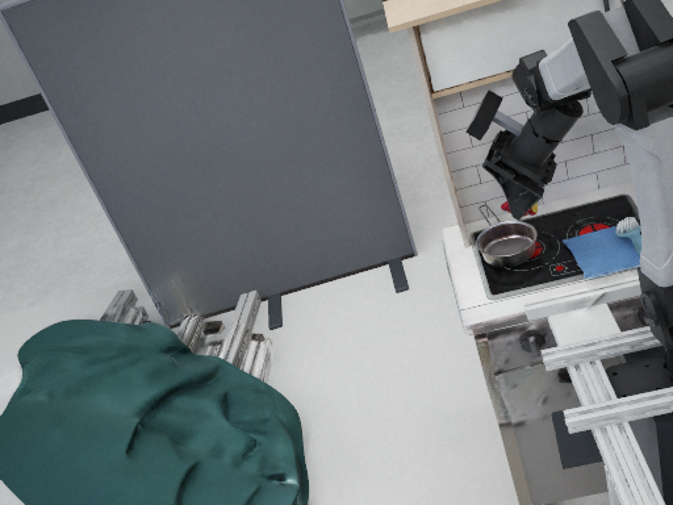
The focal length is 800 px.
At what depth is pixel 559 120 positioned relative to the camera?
1.119 m

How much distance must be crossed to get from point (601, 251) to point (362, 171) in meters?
0.997

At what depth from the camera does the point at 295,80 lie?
202.7cm

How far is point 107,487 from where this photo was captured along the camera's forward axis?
1.828 m

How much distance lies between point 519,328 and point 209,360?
1.068 metres

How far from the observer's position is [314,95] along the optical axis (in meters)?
2.053

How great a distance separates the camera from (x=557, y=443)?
1402 mm

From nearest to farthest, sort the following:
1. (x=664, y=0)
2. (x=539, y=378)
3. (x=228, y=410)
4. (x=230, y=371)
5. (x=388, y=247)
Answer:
1. (x=664, y=0)
2. (x=539, y=378)
3. (x=228, y=410)
4. (x=230, y=371)
5. (x=388, y=247)

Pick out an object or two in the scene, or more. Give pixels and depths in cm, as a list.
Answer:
- silver metal pot (506, 246): 136.3 cm

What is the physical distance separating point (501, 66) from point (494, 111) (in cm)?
9.1

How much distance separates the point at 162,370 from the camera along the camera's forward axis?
2.092 m

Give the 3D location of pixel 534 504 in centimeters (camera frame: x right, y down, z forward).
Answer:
(36.7, 46.7, 149.2)

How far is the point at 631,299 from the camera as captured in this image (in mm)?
1227

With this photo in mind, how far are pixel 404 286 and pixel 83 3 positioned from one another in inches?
42.83

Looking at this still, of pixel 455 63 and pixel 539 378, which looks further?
pixel 539 378

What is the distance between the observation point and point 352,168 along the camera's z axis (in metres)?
2.176

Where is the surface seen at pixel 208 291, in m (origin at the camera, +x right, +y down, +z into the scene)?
(-0.375, 0.113, 2.353)

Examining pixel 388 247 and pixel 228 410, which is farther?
pixel 388 247
